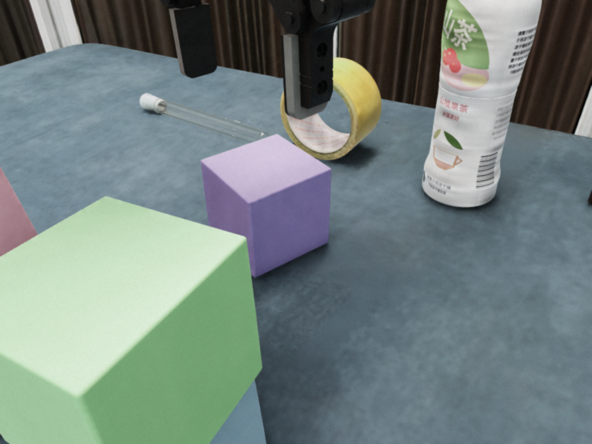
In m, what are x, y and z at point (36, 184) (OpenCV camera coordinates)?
(-0.257, -0.037, 0.460)

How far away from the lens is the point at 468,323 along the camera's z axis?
0.987ft

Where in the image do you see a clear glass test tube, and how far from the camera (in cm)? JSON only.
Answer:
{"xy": [232, 128], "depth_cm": 51.7}

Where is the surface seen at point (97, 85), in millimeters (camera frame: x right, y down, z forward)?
(-293, -201, 684)

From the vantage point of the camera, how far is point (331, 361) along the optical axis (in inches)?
11.05

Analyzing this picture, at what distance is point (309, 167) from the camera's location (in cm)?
33.2

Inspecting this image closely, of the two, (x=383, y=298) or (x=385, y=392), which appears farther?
(x=383, y=298)

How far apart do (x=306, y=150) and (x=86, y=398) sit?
1.312 ft

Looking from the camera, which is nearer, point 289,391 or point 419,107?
point 289,391

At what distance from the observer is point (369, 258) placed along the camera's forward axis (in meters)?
0.35

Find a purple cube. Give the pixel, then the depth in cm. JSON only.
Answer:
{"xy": [289, 199], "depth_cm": 32.0}

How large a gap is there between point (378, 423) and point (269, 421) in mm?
59

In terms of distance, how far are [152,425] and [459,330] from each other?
0.22 metres

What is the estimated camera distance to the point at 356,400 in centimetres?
25.9

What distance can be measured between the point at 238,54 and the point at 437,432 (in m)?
0.83

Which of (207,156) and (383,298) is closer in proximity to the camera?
(383,298)

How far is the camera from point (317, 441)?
24.1 centimetres

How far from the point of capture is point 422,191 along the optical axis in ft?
1.40

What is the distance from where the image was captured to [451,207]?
406mm

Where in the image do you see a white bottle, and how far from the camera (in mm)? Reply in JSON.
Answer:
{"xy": [472, 141], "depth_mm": 367}
